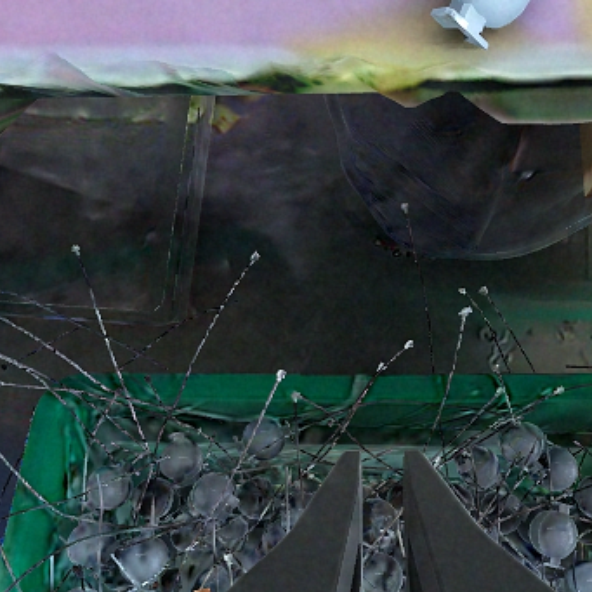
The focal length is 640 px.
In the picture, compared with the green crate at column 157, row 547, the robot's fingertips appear higher.
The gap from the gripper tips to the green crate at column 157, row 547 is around 25.7 centimetres.
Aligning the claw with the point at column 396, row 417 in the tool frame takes 1.2 centimetres to the right and 14.1 centimetres down.
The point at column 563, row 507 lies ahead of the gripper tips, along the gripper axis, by 15.4 centimetres.
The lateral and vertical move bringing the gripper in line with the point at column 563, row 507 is 9.6 centimetres to the right and 15.8 centimetres down.
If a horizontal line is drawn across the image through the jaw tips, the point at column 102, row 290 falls above it.
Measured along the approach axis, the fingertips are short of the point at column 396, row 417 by 21.0 centimetres.
